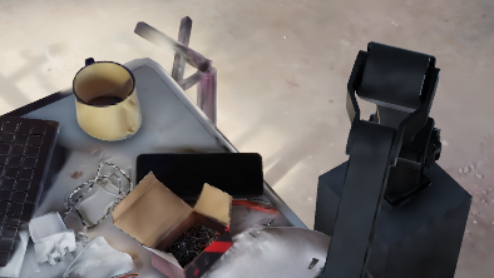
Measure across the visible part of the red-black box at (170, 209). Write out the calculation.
True size ≈ 13.5 cm
Edges: (141, 180), (219, 257)
Apparent size = sqrt((219 - 141)^2 + (257 - 180)^2) = 110 px
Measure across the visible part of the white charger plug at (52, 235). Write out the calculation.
True size ≈ 5.3 cm
Edges: (47, 214), (57, 256)
Apparent size = sqrt((57 - 47)^2 + (256 - 214)^2) = 43 px
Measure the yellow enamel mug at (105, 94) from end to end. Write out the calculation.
True size ≈ 10.4 cm
Edges: (100, 61), (113, 140)
Apparent size = sqrt((113 - 100)^2 + (140 - 61)^2) = 80 px
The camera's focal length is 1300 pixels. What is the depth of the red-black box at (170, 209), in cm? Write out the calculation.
Distance from the camera = focal length * true size / apparent size = 1300 * 13.5 / 110 = 159.5 cm
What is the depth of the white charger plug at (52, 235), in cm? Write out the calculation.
Distance from the camera = focal length * true size / apparent size = 1300 * 5.3 / 43 = 160.2 cm
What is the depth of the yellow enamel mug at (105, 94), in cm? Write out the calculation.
Distance from the camera = focal length * true size / apparent size = 1300 * 10.4 / 80 = 169.0 cm
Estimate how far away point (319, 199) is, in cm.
170.1
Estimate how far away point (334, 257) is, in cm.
127.6
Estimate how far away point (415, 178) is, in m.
1.619
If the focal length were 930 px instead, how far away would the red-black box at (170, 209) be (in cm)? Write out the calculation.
Distance from the camera = focal length * true size / apparent size = 930 * 13.5 / 110 = 114.1 cm
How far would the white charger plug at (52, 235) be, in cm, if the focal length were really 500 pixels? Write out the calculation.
Distance from the camera = focal length * true size / apparent size = 500 * 5.3 / 43 = 61.6 cm
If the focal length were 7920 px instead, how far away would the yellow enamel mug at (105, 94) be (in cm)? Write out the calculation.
Distance from the camera = focal length * true size / apparent size = 7920 * 10.4 / 80 = 1029.6 cm
